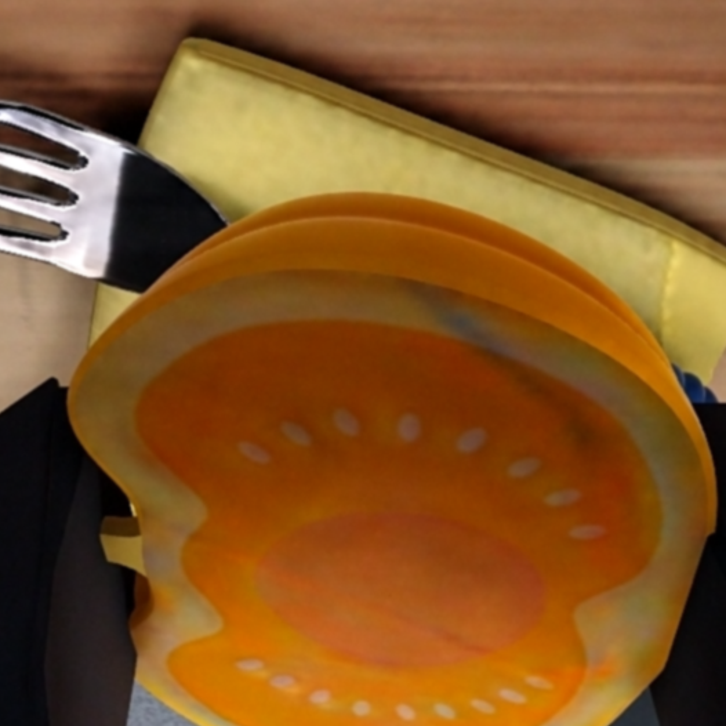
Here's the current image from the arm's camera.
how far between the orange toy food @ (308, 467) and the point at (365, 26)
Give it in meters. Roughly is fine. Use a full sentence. From the orange toy food @ (308, 467) to the point at (365, 26) it is 0.09 m.
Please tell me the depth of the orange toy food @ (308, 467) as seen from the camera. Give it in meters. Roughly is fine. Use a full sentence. The orange toy food @ (308, 467) lies at roughly 0.07 m from the camera.
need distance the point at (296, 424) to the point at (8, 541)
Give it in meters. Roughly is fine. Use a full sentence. distance from the point at (296, 424) to the point at (8, 541) is roughly 0.02 m
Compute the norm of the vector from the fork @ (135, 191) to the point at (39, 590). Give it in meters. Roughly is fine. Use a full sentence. The vector from the fork @ (135, 191) to the point at (39, 590) has a length of 0.10 m.
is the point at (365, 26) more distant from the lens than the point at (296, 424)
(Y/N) Y
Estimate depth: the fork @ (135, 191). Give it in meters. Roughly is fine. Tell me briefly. The camera is separated from the fork @ (135, 191) by 0.16 m.
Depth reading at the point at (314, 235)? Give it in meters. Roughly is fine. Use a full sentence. Relative to the camera, the point at (314, 235) sits at a depth of 0.06 m.
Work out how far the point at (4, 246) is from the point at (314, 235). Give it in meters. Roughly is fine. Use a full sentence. The vector from the point at (4, 246) to the point at (314, 235) has a length of 0.11 m.
